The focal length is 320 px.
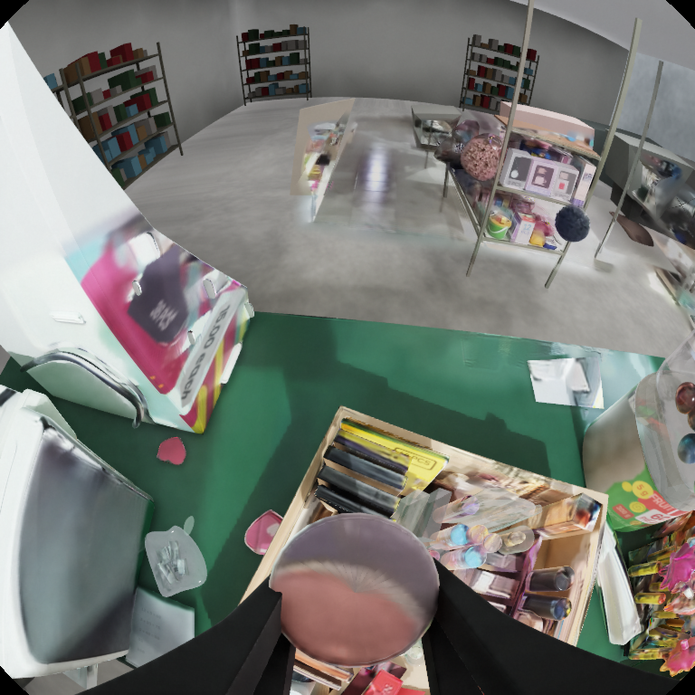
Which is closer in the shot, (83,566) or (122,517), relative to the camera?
(83,566)

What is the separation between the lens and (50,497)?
14.3 cm

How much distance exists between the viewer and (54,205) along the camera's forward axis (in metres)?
0.12

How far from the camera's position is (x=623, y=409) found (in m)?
0.26

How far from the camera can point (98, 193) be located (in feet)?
0.47

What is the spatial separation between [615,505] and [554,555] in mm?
91

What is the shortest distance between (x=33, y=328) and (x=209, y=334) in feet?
0.64

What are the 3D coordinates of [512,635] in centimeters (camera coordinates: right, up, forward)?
(2.5, -4.4, 3.1)

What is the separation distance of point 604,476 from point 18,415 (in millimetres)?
540

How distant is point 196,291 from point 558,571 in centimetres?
39.1

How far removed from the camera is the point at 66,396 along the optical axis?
0.34m

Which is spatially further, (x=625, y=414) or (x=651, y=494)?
(x=625, y=414)

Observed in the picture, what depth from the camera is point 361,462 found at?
209 millimetres

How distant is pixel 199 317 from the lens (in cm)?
30.3

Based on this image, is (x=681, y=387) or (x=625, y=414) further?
(x=625, y=414)

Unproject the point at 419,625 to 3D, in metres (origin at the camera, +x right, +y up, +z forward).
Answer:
(0.014, -0.056, 0.047)

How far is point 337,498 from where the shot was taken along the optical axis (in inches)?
7.60
